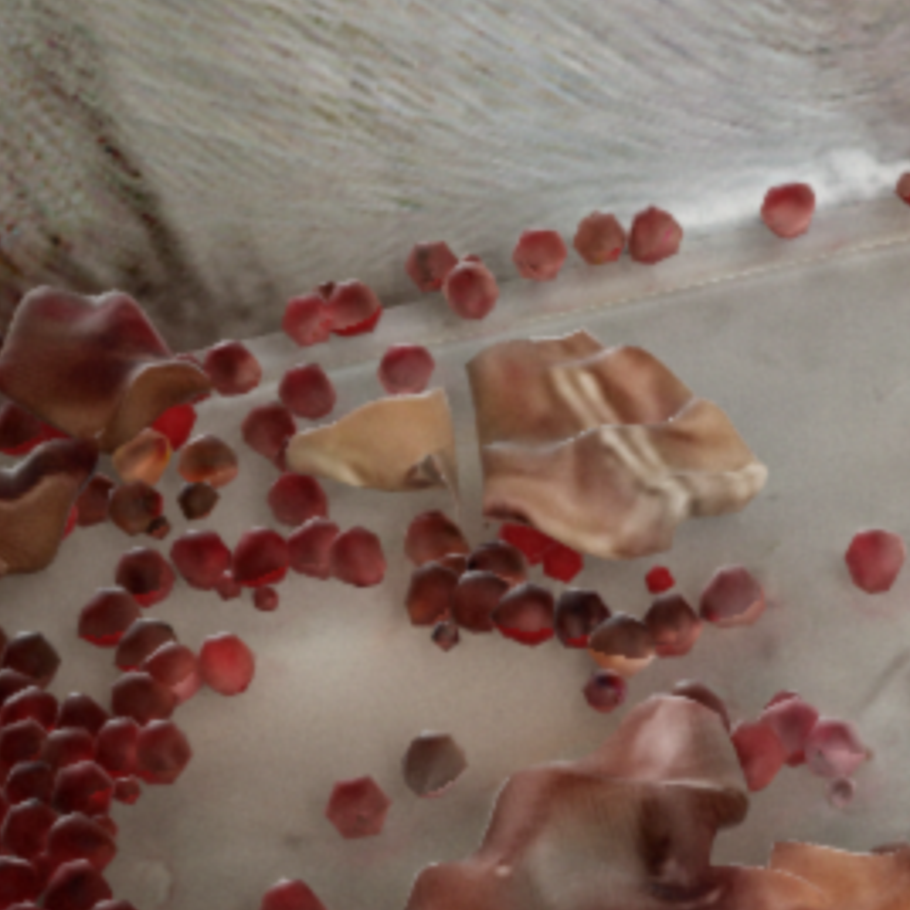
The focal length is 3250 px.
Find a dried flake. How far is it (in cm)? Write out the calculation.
Pixel: (575, 453)
Edges: (479, 457), (736, 428)
Size in the image = sqrt((736 - 479)^2 + (457 - 428)^2) = 259 px
Physical size ≈ 2.0 cm
Depth = focal length * physical size / size in the image = 3250 * 2.0 / 259 = 25.1 cm
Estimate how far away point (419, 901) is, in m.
0.222
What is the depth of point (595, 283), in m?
0.282
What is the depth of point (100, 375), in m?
0.268
